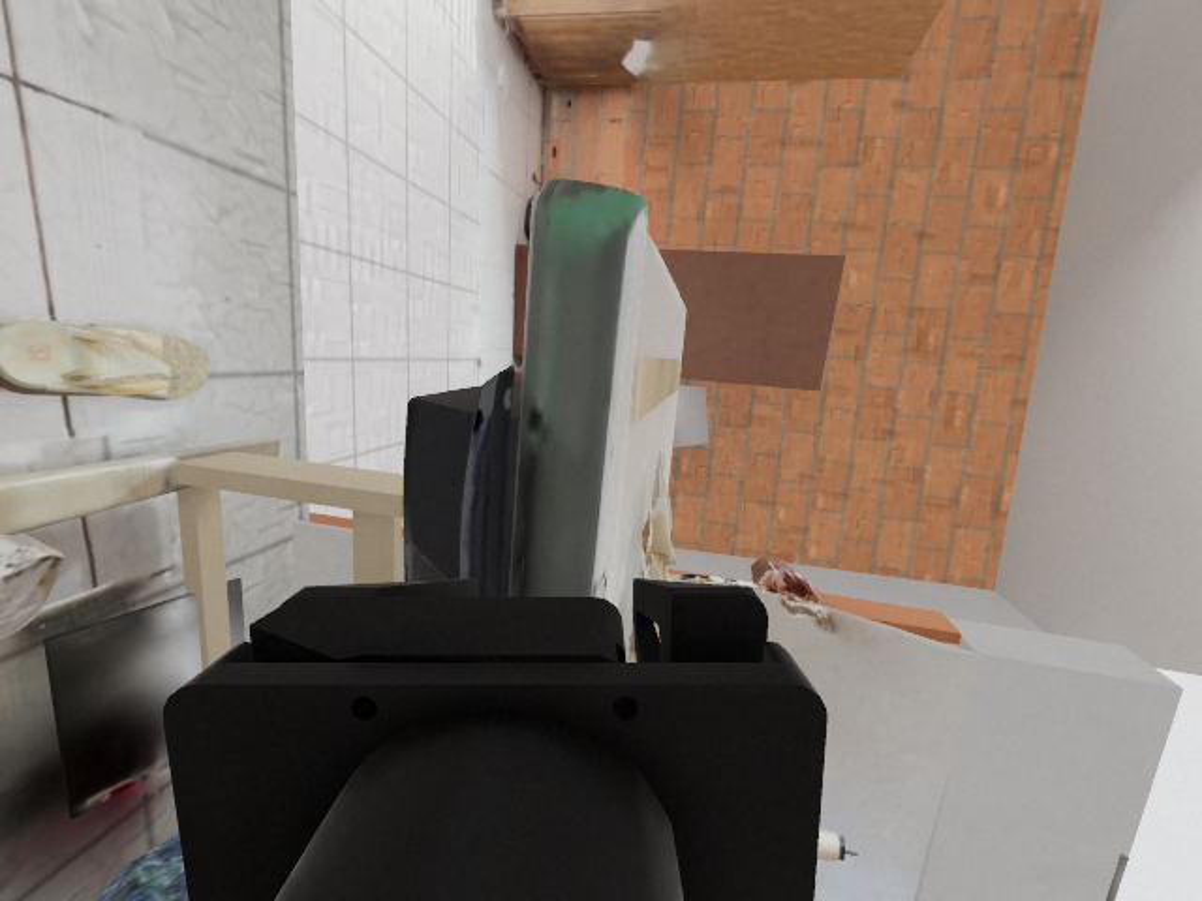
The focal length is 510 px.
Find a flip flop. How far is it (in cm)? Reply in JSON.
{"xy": [115, 359], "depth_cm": 66.5}
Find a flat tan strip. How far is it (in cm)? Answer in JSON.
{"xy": [639, 372], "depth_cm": 31.8}
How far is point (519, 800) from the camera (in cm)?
6.2
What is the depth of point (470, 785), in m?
0.063
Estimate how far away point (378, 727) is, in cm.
7.8
